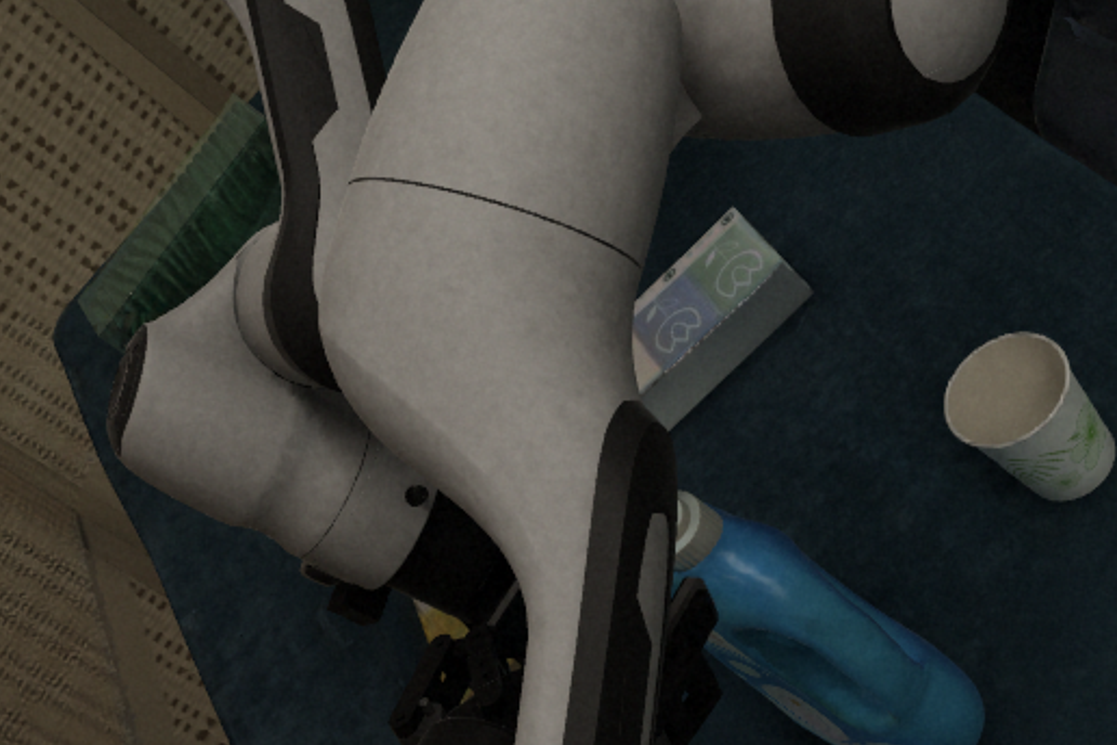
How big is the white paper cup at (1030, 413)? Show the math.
Actual size ≈ 10.1 cm
Endpoints: (970, 353), (1099, 482)
Size in pixels = √((1099 - 970)² + (482 - 353)²) = 182 px
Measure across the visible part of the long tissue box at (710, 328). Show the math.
Actual size ≈ 8.2 cm
Endpoints: (661, 277), (741, 361)
Size in pixels = √((741 - 661)² + (361 - 277)²) = 116 px
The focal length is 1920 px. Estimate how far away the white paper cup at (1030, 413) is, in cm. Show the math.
Depth = focal length · actual size / size in pixels = 1920 · 10.1 / 182 = 106.5 cm
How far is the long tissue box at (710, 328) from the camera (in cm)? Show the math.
Depth = focal length · actual size / size in pixels = 1920 · 8.2 / 116 = 135.7 cm
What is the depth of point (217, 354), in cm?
102.1
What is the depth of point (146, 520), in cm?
168.5
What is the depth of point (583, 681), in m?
0.61
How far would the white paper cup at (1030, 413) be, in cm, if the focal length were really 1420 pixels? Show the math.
Depth = focal length · actual size / size in pixels = 1420 · 10.1 / 182 = 78.8 cm
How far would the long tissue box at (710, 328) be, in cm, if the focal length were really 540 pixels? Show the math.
Depth = focal length · actual size / size in pixels = 540 · 8.2 / 116 = 38.2 cm
